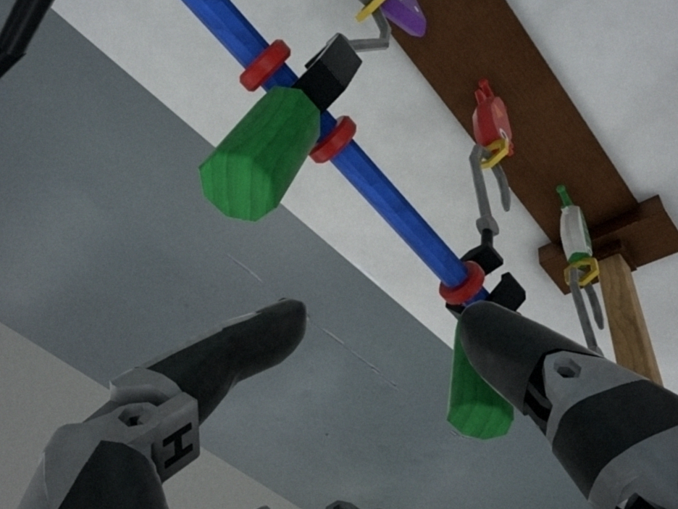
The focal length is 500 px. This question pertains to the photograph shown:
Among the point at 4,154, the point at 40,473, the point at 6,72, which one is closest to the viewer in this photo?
the point at 40,473

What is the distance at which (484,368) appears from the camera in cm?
9.4

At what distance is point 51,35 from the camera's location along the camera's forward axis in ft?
3.925

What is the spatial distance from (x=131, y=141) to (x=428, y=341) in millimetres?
1021

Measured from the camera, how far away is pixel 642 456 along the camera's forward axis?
6.7 cm

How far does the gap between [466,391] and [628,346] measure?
0.190 metres

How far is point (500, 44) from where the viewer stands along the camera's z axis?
11.18 inches

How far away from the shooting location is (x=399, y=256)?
40.7 centimetres

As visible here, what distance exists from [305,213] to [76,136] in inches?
48.07

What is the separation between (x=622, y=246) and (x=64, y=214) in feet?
5.388

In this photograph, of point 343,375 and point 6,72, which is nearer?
point 6,72

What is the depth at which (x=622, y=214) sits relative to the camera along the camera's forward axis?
1.082 feet

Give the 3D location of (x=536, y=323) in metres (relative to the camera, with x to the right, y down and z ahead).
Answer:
(0.037, 0.013, 0.093)

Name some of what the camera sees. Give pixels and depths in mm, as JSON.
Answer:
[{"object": "redfish", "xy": [493, 133], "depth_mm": 239}, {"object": "green cylinder hook", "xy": [262, 168], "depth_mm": 96}, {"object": "mackerel", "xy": [571, 233], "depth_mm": 277}]

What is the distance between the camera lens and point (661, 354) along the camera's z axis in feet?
1.327

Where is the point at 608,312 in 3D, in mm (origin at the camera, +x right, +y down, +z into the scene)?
(160, 34, 297)

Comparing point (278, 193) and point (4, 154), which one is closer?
point (278, 193)

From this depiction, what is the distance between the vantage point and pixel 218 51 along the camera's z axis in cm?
33.5
